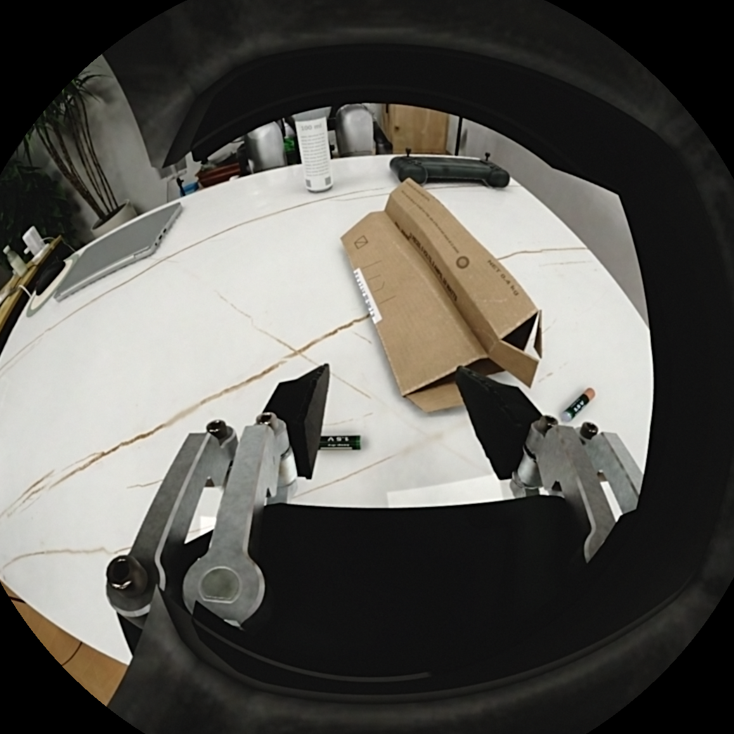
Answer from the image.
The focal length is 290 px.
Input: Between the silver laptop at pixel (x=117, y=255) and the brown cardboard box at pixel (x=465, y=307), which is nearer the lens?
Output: The brown cardboard box.
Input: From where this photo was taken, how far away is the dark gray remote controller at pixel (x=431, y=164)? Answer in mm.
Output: 385 mm.
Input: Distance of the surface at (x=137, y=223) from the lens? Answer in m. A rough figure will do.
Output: 0.41 m.
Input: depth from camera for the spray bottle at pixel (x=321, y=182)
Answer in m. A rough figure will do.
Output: 0.38 m.
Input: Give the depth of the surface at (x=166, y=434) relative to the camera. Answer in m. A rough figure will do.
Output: 0.20 m.
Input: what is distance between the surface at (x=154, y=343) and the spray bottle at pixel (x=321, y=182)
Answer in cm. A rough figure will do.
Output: 33 cm.
